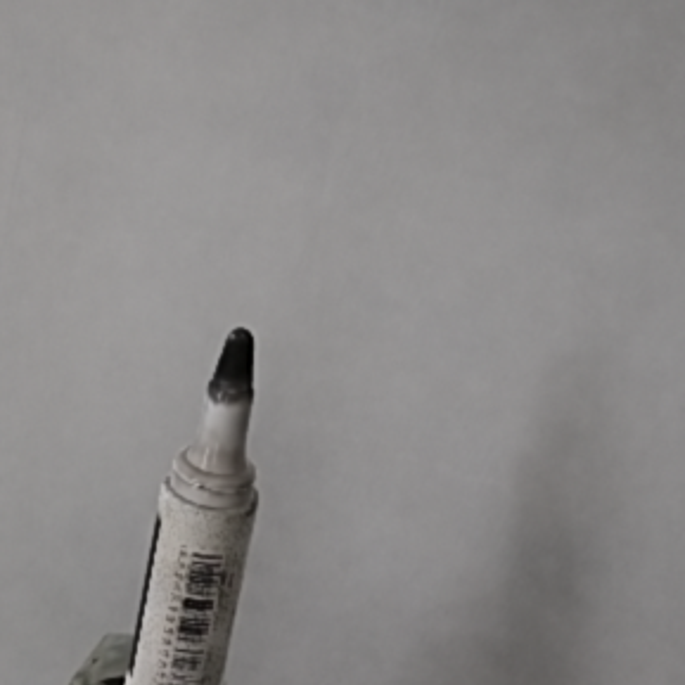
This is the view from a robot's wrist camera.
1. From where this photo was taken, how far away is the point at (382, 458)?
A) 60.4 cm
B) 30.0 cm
B) 30.0 cm
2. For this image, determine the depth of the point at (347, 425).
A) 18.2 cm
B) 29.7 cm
B) 29.7 cm
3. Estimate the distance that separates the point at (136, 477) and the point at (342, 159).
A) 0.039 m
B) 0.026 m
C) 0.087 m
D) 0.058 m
C) 0.087 m
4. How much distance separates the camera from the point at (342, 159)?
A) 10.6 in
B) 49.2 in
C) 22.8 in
A) 10.6 in
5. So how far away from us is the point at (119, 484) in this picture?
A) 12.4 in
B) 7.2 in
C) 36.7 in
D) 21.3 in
A) 12.4 in
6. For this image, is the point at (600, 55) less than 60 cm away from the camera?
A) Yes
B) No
A) Yes
